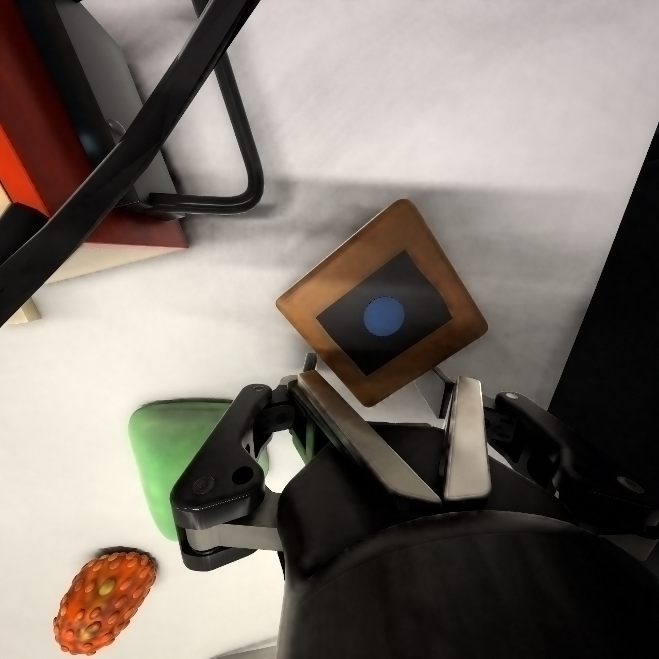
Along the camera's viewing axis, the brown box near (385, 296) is 128 mm out.
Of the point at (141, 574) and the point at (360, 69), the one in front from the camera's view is the point at (360, 69).
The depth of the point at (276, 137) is 141 mm.
